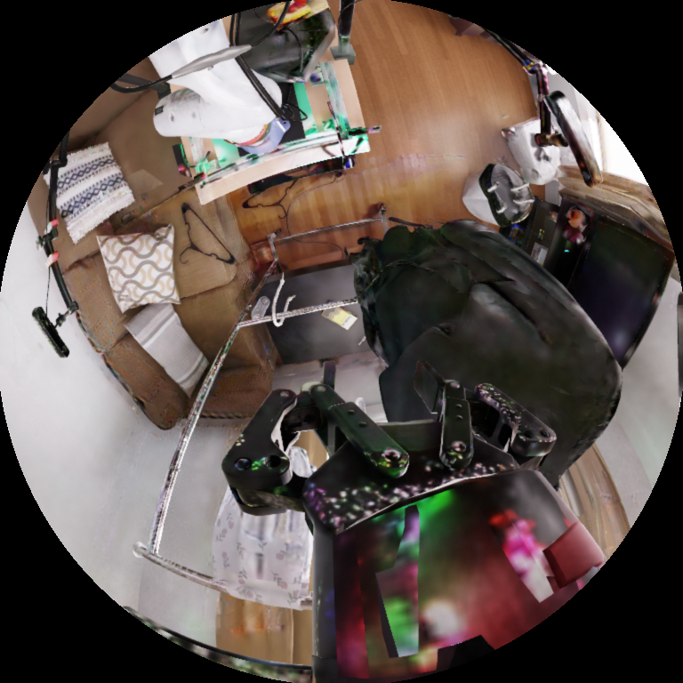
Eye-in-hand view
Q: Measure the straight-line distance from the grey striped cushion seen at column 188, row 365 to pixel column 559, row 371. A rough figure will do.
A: Straight line: 66 inches.
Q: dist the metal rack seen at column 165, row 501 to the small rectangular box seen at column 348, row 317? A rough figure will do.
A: Looks like 45 inches.
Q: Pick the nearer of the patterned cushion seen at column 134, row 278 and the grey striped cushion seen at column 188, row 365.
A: The nearer one is the patterned cushion.
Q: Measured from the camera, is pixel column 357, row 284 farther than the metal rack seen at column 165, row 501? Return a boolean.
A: true
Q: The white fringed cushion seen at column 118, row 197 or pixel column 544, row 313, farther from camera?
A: That would be the white fringed cushion seen at column 118, row 197.
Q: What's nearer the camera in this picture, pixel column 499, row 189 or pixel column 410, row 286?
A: Pixel column 410, row 286 is the nearer one.
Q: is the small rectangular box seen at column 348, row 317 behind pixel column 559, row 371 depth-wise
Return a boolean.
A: true
